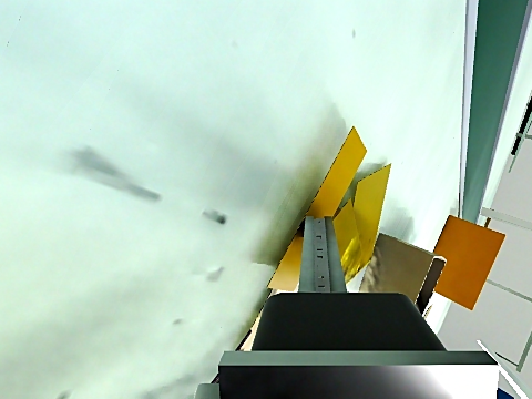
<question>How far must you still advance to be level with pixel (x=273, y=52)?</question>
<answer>1.3 cm in the pointing direction.</answer>
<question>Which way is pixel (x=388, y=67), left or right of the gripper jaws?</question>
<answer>My answer: right.</answer>
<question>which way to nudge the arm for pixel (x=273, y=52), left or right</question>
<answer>Left, as far as I can tell.</answer>
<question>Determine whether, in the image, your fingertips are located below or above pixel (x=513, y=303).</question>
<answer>In the image, the fingertips are above pixel (x=513, y=303).</answer>
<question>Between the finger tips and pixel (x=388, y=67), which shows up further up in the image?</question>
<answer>In the image, pixel (x=388, y=67) appears further up.</answer>
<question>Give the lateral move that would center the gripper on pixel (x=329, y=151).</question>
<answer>Looks like 0.7 cm to the right.</answer>
